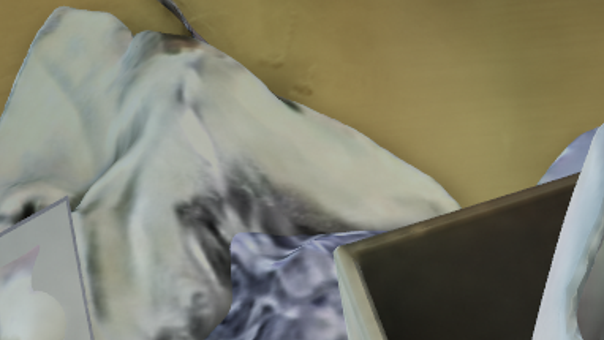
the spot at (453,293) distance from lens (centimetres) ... 137
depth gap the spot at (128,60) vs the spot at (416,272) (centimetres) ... 41
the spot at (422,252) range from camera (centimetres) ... 135
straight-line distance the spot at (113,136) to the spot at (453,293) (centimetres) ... 39
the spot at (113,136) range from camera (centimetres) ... 173
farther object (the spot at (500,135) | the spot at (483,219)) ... spot at (500,135)
